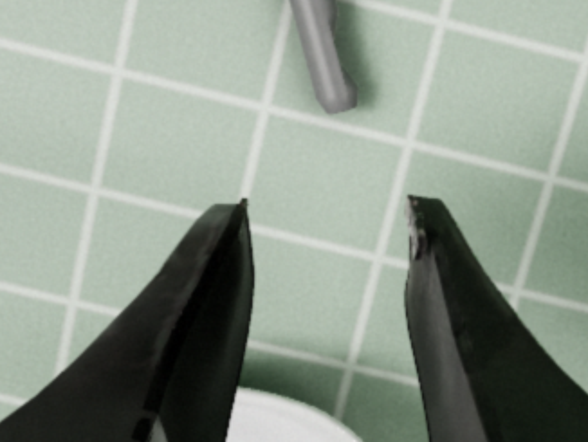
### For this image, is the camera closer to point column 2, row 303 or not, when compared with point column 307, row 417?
nope

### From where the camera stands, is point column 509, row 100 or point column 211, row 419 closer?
The nearer one is point column 211, row 419.

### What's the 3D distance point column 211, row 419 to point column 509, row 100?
About 5.4 in, straight-line.

